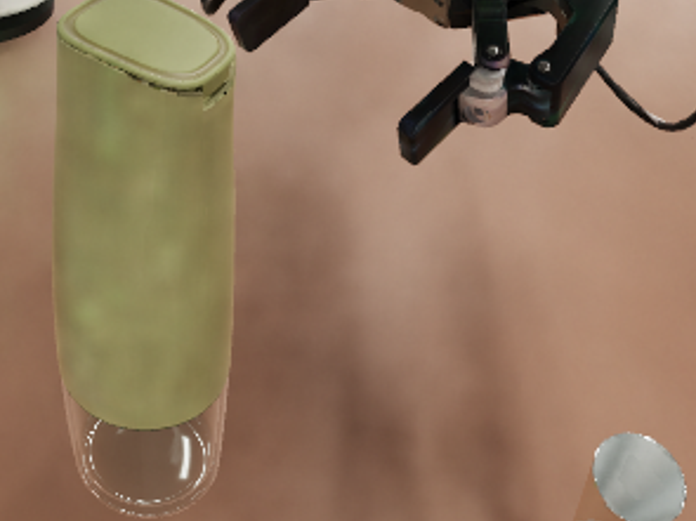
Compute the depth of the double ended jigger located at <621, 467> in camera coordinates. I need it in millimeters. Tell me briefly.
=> Depth: 291 mm.
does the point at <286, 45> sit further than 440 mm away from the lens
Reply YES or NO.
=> YES
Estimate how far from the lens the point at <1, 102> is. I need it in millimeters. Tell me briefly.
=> The point at <1, 102> sits about 540 mm away.
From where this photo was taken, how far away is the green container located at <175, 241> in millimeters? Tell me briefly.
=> I'd estimate 219 mm.
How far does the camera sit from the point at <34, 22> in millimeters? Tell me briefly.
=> The depth is 619 mm.
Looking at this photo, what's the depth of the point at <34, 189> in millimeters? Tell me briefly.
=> Maybe 478 mm.
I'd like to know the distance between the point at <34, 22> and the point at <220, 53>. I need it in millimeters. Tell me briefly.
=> That's roughly 516 mm.
